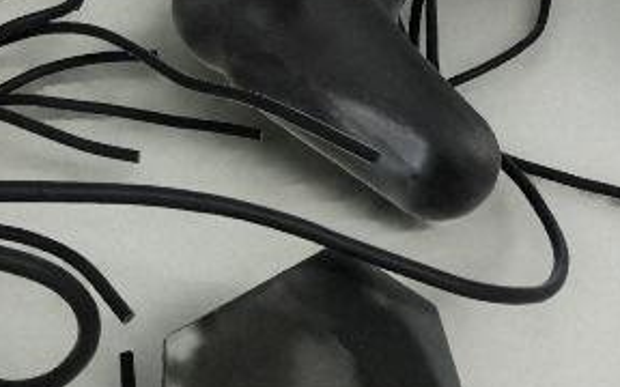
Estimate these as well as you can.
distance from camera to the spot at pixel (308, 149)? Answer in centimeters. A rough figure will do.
The camera is 24 cm from the spot at pixel (308, 149).
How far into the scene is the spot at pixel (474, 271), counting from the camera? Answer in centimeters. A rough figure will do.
Depth: 21 cm.
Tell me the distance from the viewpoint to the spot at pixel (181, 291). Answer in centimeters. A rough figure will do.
The spot at pixel (181, 291) sits about 21 cm away.
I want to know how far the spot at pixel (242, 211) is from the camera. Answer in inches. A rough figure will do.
It's about 6 in away.
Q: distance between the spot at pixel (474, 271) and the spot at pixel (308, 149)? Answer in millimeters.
Approximately 63 mm.
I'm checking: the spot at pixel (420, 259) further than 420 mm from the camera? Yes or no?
No.
